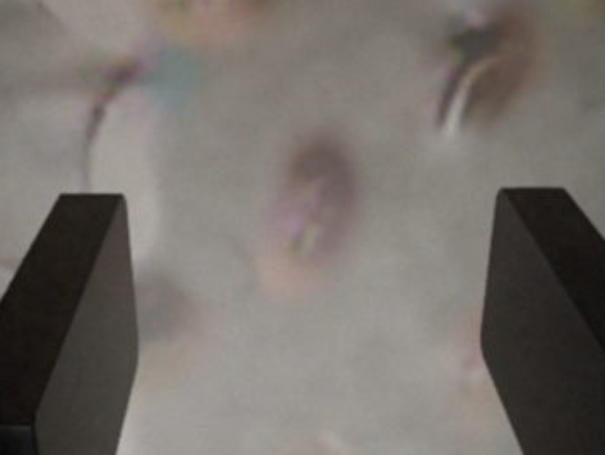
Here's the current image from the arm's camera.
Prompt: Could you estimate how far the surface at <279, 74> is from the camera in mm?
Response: 186 mm

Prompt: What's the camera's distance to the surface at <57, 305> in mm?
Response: 66 mm

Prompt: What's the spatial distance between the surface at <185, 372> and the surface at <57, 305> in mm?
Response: 133 mm

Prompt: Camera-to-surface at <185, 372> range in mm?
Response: 197 mm

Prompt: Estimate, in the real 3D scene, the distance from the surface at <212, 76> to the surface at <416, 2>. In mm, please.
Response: 49 mm

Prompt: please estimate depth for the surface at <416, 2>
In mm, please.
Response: 187 mm

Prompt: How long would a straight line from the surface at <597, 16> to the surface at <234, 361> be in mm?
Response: 116 mm

